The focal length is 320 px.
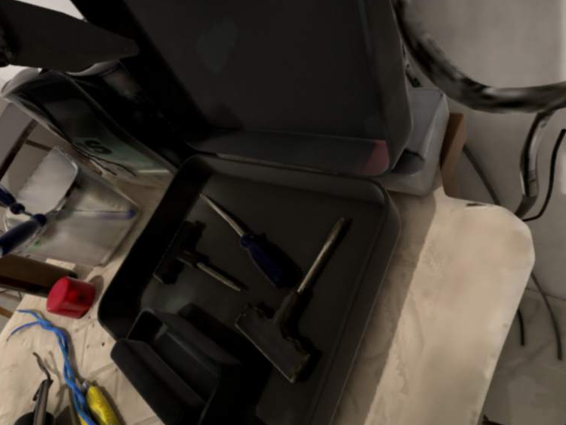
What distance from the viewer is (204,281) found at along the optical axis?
386 mm

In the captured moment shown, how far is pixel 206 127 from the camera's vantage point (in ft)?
1.472

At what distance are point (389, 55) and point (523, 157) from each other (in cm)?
12.7

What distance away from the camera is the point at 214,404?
26.9cm

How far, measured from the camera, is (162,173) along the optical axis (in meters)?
0.483

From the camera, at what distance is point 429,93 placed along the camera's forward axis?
29.7cm

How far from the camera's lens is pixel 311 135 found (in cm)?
34.3

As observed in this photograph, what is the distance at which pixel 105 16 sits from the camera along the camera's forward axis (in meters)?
0.343

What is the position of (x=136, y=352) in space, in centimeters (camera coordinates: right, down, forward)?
(-14.3, 13.8, 31.8)

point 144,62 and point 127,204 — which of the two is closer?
point 144,62

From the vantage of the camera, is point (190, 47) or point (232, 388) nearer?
point (232, 388)

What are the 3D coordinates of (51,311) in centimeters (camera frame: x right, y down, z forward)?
(-33.4, 14.3, 46.8)

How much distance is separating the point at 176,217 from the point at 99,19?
0.803 feet

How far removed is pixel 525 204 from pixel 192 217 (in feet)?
1.251

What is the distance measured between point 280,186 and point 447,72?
263 millimetres

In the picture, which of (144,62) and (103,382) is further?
(103,382)

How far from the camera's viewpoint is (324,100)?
0.972 feet
